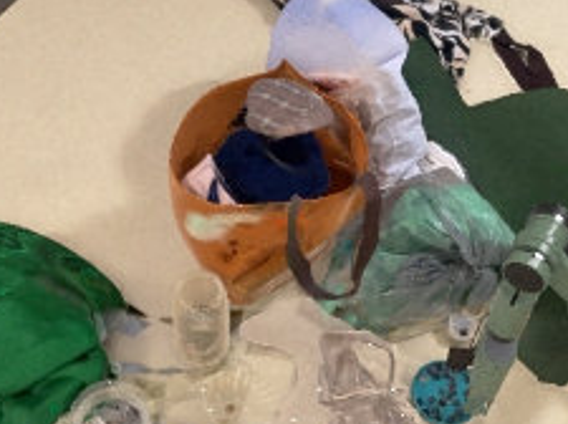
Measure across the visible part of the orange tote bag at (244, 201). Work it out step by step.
Physical size: about 28.1 cm
Edges: (176, 224), (368, 160)
Size in pixels = sqrt((368 - 176)^2 + (224 - 160)^2) = 202 px
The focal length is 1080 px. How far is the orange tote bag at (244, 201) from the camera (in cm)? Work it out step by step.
Depth = focal length * physical size / size in pixels = 1080 * 28.1 / 202 = 150.2 cm
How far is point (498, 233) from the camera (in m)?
1.608
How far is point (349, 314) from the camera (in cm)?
160.9
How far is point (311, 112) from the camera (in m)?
1.484
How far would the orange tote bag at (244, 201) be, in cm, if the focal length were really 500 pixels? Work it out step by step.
Depth = focal length * physical size / size in pixels = 500 * 28.1 / 202 = 69.6 cm
